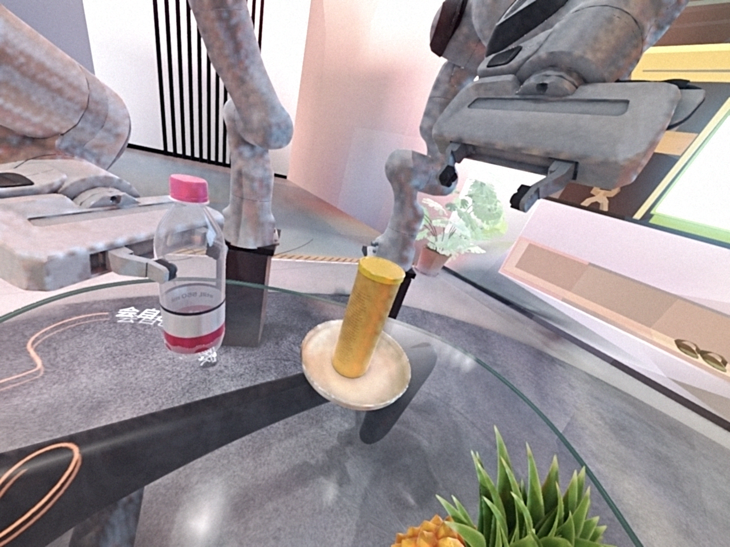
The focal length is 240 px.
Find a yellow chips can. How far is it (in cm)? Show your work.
Position in the image: (361, 344)
Edges: (339, 374), (385, 259)
Apparent size = sqrt((385 - 339)^2 + (374 - 259)^2) = 124 px
Actual size ≈ 20.9 cm
Distance = focal length * actual size / apparent size = 240 * 20.9 / 124 = 40.5 cm
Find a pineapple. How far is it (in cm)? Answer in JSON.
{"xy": [535, 518], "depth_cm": 12.5}
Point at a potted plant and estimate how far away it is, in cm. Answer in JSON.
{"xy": [447, 245], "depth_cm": 196.6}
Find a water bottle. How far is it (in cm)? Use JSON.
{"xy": [189, 337], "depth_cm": 27.7}
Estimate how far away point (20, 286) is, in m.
0.182
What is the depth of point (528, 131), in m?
0.223
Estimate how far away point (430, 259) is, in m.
2.036
